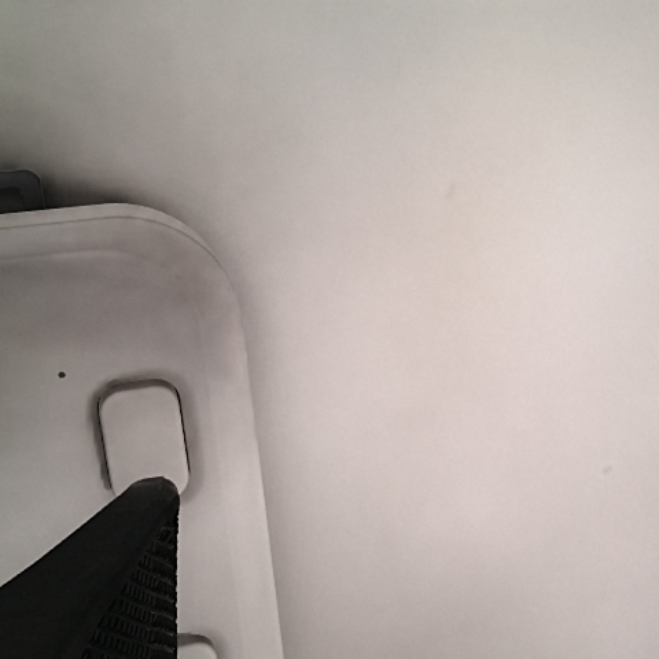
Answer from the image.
Q1. Need to know: does aligning with point (94, 191) require a leftward move of the jaws?
Options: No | Yes
A1. Yes

Q2. gap between jaw tips and point (59, 287)?
Options: 6.6 cm | 4.6 cm
A2. 6.6 cm

Q3. How far ahead, along the approach direction, is point (94, 191) from the gripper fingers?
Options: 9.7 cm | 6.1 cm | 3.8 cm | 15.4 cm
A3. 6.1 cm

